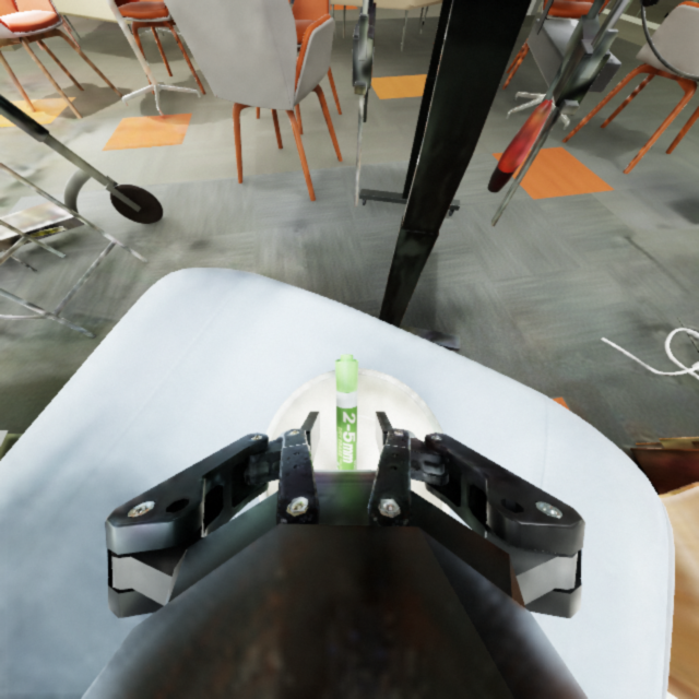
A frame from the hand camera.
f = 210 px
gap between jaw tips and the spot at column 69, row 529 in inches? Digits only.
9.7

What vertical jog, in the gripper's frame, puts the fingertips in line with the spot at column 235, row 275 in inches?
up: 5.8

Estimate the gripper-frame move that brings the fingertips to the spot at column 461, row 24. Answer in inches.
right: 5.0 / up: 16.4 / forward: 3.5

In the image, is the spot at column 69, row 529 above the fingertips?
no

